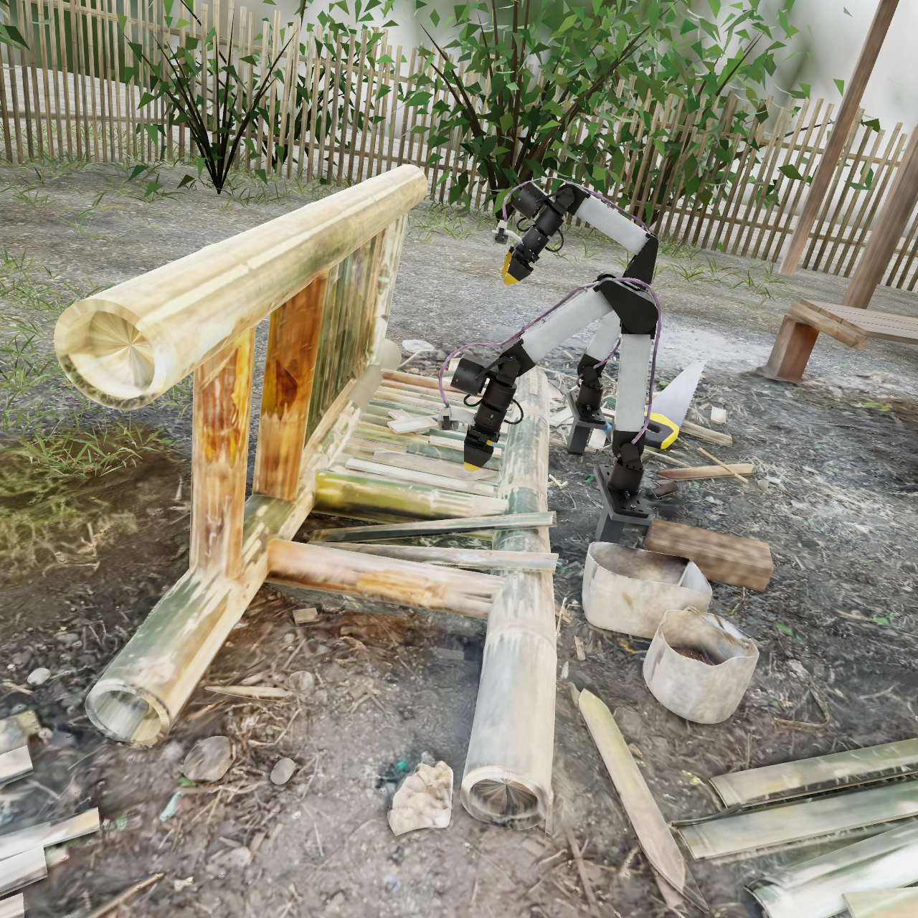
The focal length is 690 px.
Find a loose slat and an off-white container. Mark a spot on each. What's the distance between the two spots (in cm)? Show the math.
Loose slat: pixel (502, 523), depth: about 130.7 cm
Off-white container: pixel (636, 598), depth: about 121.8 cm
Gap in the image plane: about 26.3 cm
Depth gap = 130.7 - 121.8 = 8.9 cm
Straight-line distance = sqrt(gap in the image plane^2 + depth gap^2) = sqrt(26.3^2 + 8.9^2) = 27.8 cm
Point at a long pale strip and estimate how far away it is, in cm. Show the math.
Position in the image: (428, 479)
Opposite edges: (347, 462), (493, 491)
Size in pixels = sqrt((493 - 347)^2 + (491 - 462)^2) = 149 px
Actual size: about 31.8 cm
Distance = focal length * actual size / size in pixels = 690 * 31.8 / 149 = 147.3 cm
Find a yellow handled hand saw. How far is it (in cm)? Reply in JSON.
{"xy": [676, 404], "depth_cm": 215.2}
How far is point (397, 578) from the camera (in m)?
1.15
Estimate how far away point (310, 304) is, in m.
1.08
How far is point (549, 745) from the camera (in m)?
0.90
